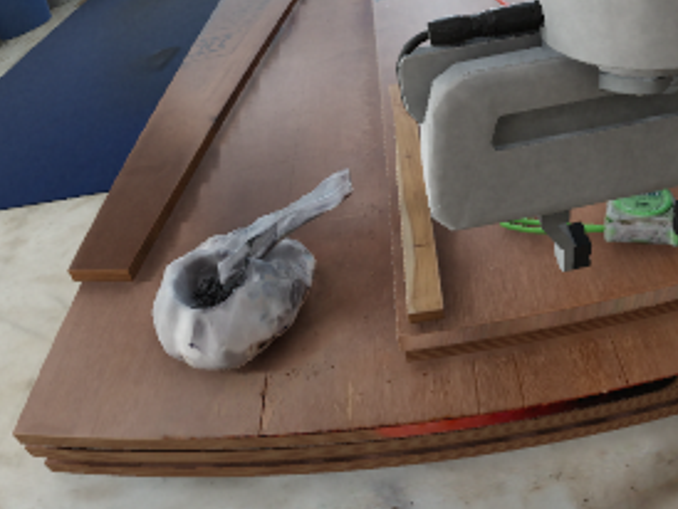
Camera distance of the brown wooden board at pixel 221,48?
Around 47 inches

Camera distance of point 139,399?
Around 22 inches

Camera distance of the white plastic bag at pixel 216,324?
Around 22 inches

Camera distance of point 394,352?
Around 22 inches

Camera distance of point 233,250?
Around 25 inches

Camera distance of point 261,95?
Around 40 inches

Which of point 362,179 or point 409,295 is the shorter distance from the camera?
Point 409,295

